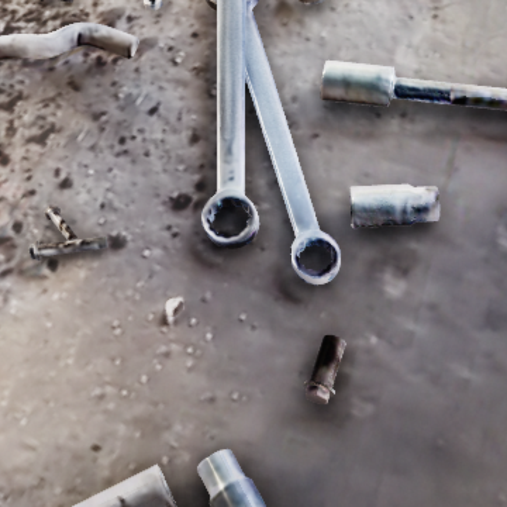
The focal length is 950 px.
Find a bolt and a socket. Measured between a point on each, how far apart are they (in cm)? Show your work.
Bolt: at (330, 347), depth ≈ 43.2 cm
Socket: at (407, 197), depth ≈ 45.4 cm
Difference across the image ≈ 8.0 cm
Depth difference = 45.4 - 43.2 = 2.2 cm
Total distance = √(difference across the image² + depth difference²) = √(8.0² + 2.2²) = 8.3 cm
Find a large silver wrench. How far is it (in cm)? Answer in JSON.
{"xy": [303, 214], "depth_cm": 46.9}
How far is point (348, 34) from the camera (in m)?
0.528
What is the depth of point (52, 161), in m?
0.503
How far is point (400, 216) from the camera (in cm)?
45.5
